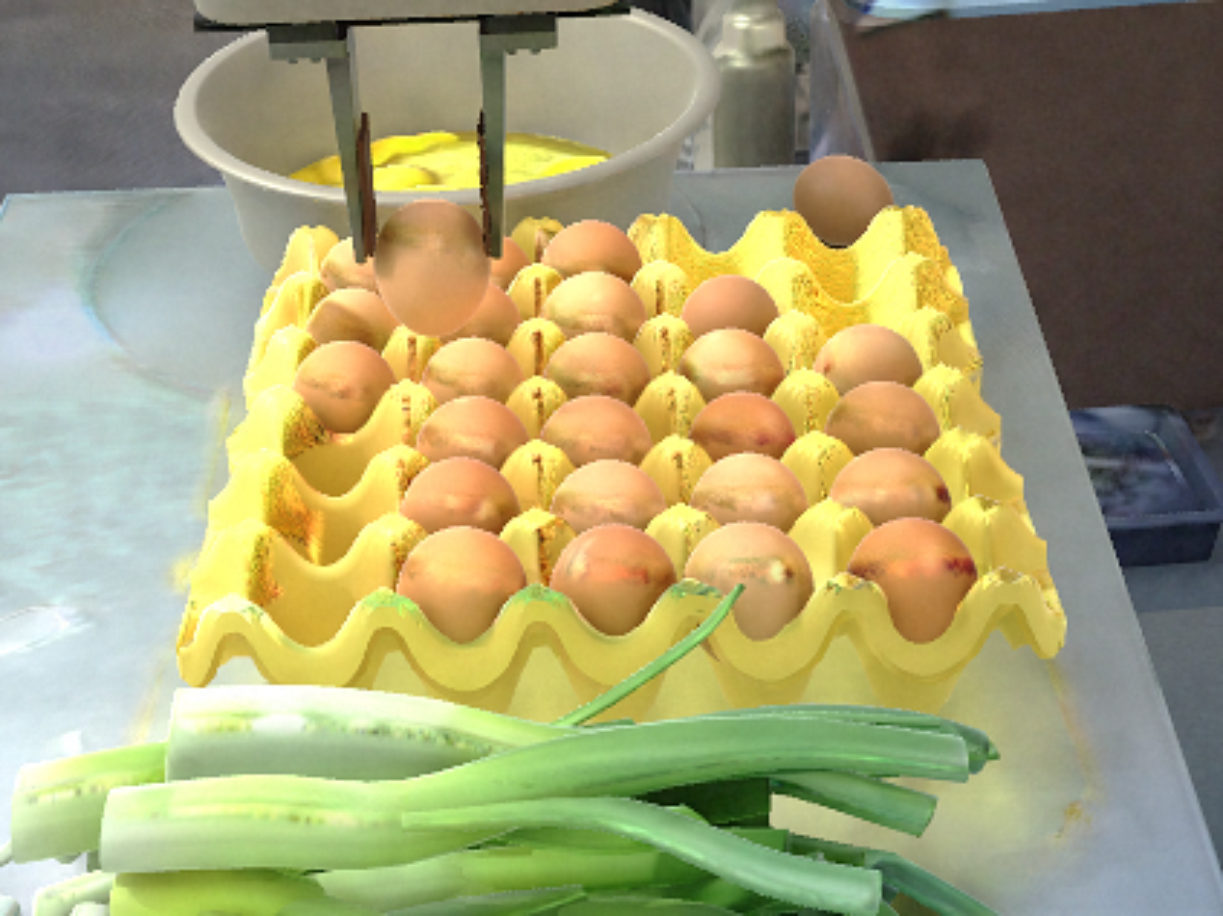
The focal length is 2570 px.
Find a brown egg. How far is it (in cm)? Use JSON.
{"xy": [443, 249], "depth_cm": 92.5}
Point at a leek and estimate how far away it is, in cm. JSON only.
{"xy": [70, 824], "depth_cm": 76.6}
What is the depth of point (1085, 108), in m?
2.45
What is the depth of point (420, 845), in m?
0.68
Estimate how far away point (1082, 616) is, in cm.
93.9
